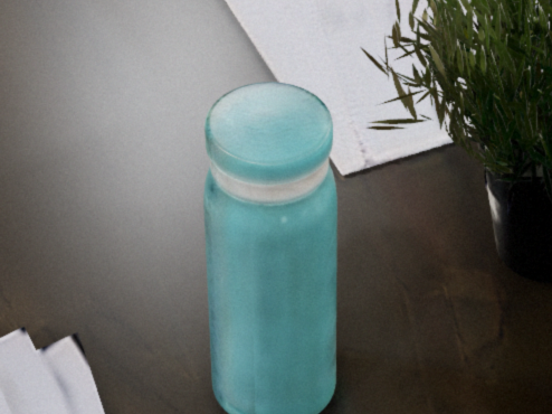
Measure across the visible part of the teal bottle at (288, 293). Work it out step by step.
Actual size: about 6.8 cm
Edges: (208, 295), (336, 292)
Size in the image = sqrt((336 - 208)^2 + (295 - 292)^2) = 128 px
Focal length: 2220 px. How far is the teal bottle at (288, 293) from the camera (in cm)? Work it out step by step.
Distance = focal length * actual size / size in the image = 2220 * 6.8 / 128 = 117.9 cm
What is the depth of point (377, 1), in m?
1.504
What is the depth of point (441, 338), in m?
1.281
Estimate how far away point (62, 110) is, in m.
1.422
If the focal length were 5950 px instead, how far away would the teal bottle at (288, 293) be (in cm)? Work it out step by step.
Distance = focal length * actual size / size in the image = 5950 * 6.8 / 128 = 316.1 cm
